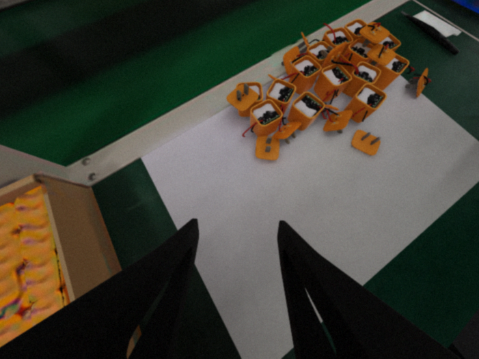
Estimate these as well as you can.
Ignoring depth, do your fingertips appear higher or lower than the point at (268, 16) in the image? In the image, the fingertips appear lower than the point at (268, 16).
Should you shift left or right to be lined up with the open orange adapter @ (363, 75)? Easy: right.
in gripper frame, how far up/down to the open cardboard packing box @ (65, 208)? Shift 3.0 cm down.
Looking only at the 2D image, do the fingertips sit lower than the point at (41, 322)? No.
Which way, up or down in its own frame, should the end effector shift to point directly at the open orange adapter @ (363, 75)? Shift up.
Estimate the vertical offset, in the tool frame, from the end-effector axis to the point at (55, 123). 1.9 cm up in the wrist view.
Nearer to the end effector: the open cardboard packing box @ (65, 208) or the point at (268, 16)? Go with the open cardboard packing box.
